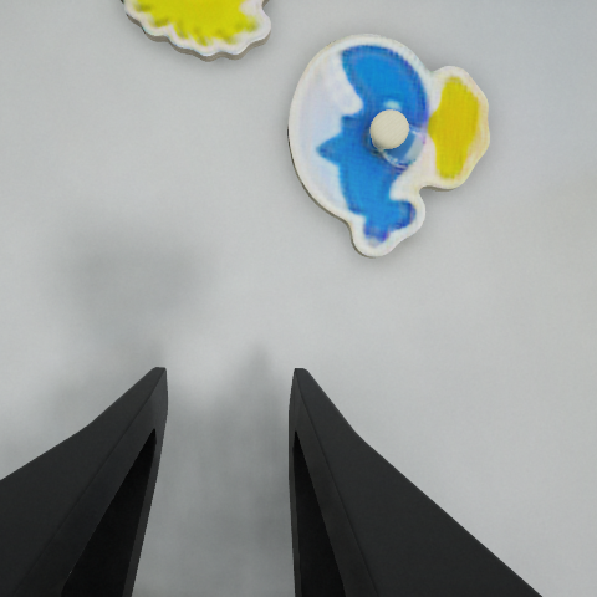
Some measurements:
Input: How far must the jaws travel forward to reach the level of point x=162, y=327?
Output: about 4.2 centimeters
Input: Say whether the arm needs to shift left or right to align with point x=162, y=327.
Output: left
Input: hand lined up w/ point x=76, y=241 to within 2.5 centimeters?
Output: nope
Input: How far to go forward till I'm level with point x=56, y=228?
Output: about 6.0 centimeters
